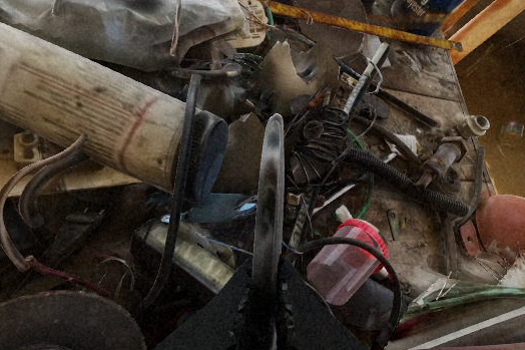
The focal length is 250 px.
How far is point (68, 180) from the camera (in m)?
0.183
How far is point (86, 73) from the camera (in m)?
0.138
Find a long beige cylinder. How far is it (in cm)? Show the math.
Pixel: (48, 104)
Opposite edges: (46, 138), (82, 57)
Apparent size = sqrt((82 - 46)**2 + (138 - 57)**2) = 89 px
True size ~ 5.2 cm
Distance = focal length * true size / apparent size = 250 * 5.2 / 89 = 14.6 cm
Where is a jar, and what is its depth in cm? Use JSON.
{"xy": [335, 277], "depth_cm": 19.0}
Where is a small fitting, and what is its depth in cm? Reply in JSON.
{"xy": [470, 123], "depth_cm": 35.2}
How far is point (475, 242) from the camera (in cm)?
31.8
